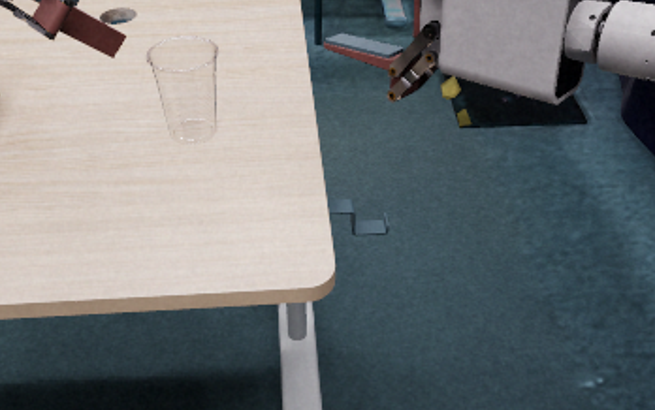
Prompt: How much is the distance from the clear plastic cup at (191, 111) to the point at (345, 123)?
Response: Looks like 126.0cm.

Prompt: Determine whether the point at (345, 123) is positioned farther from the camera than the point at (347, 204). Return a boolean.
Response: true

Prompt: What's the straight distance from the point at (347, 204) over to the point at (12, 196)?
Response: I get 32.0cm.

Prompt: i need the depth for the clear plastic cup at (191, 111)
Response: It's roughly 70.4cm from the lens.

